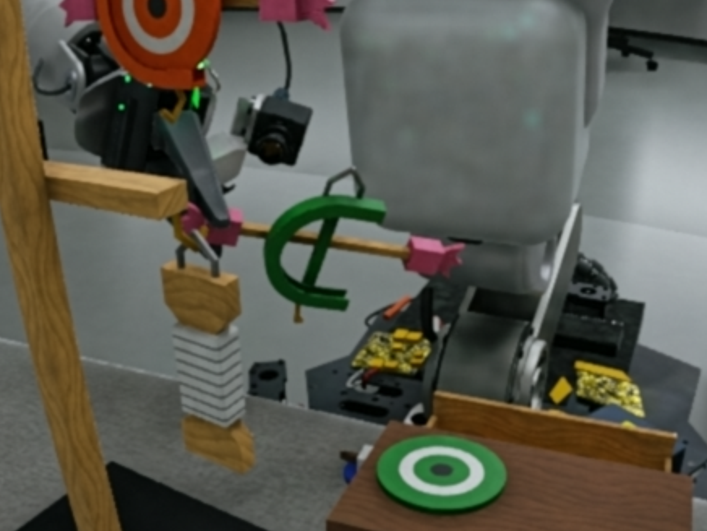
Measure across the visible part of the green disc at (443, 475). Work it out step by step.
True size ≈ 5.6 cm
Edge pixels: (376, 468), (505, 483)
Apparent size = sqrt((505 - 376)^2 + (483 - 468)^2) = 130 px
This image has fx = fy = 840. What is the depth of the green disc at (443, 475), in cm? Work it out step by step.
Depth = focal length * true size / apparent size = 840 * 5.6 / 130 = 36.2 cm
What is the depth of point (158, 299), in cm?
150.7
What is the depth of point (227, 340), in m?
0.292
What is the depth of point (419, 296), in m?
1.195
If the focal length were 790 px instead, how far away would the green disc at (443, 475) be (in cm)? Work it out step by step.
Depth = focal length * true size / apparent size = 790 * 5.6 / 130 = 34.0 cm
